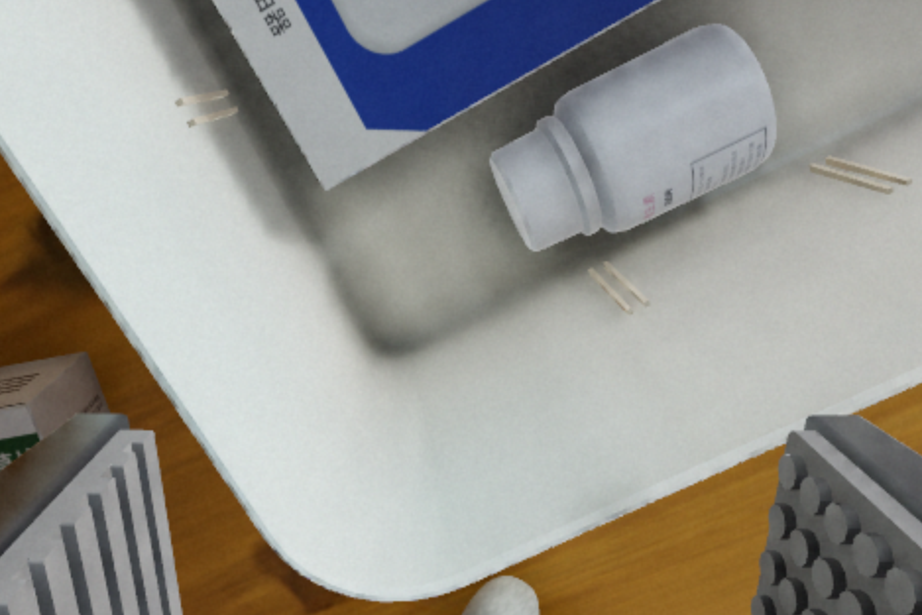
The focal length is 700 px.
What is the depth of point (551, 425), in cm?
13.0
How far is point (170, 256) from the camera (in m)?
0.105
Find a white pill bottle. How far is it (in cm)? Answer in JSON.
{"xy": [641, 142], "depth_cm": 13.9}
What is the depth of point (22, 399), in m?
0.156
